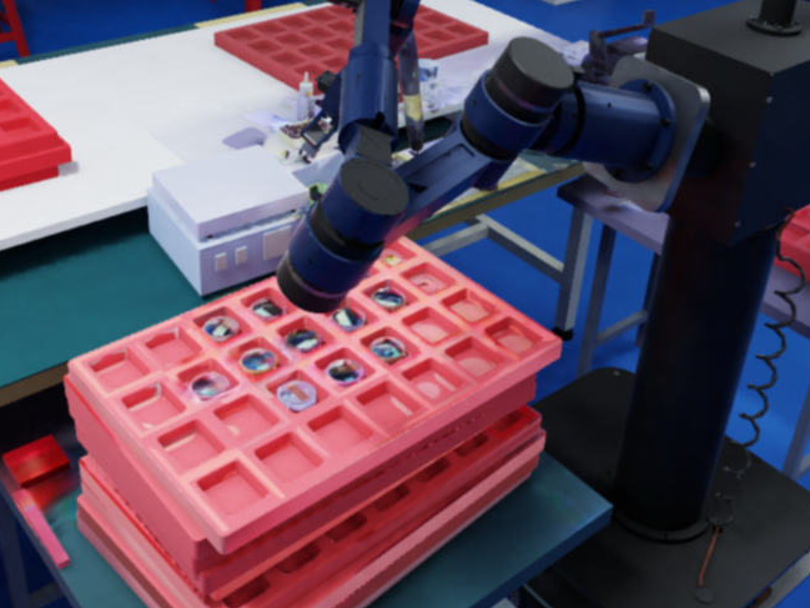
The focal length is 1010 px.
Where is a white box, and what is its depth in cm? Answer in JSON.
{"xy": [250, 205], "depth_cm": 156.6}
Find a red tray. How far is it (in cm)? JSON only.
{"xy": [268, 470], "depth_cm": 111.1}
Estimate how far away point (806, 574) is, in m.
1.751
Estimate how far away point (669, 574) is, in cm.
161.5
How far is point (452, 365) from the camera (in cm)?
128.7
